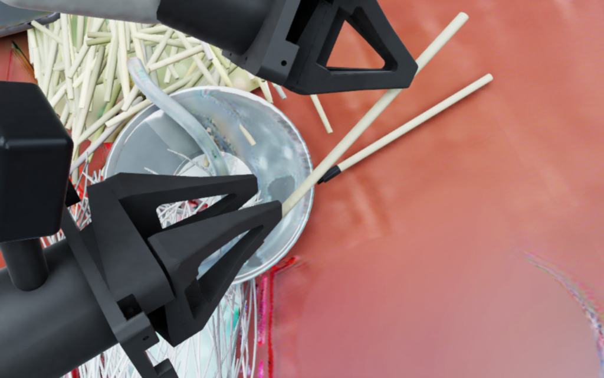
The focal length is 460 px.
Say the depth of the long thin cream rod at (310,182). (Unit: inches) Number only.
11.1
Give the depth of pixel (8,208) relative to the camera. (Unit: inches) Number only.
5.8
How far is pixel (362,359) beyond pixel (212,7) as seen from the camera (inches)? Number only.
7.2
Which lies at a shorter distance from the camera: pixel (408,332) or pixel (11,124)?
pixel (11,124)
